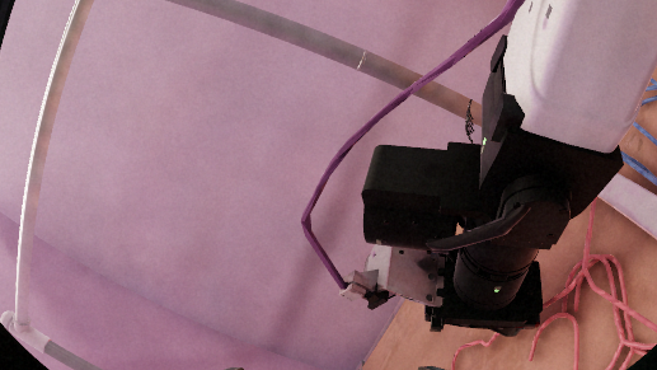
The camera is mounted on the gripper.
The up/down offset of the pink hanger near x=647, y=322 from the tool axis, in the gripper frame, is 5.6 centimetres down.
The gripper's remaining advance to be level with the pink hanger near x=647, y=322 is 4.7 centimetres.
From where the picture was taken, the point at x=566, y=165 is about 14.1 centimetres away.
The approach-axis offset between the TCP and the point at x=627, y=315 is 8.6 centimetres.
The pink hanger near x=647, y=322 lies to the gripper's right.
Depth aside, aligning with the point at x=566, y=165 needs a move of 10.1 centimetres to the right and 5.1 centimetres up.
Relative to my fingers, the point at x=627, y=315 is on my right.
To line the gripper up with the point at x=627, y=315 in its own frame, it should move 23.8 centimetres to the right and 8.7 centimetres down.
